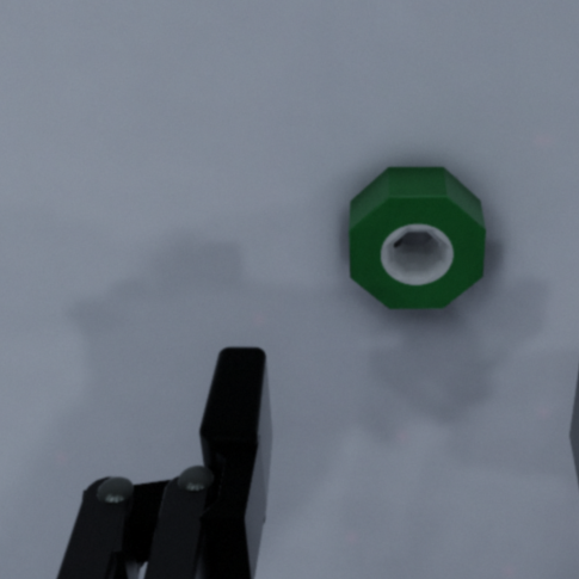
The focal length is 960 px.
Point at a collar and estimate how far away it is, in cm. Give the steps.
Location: (459, 225)
Edge pixels: (417, 167), (417, 309)
Span in the image = 309 - 167 = 142 px
Physical span: about 2.8 cm
Depth = focal length * physical span / span in the image = 960 * 2.8 / 142 = 18.9 cm
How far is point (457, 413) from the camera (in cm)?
22.4
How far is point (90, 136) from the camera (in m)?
0.19
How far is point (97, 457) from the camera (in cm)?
23.1
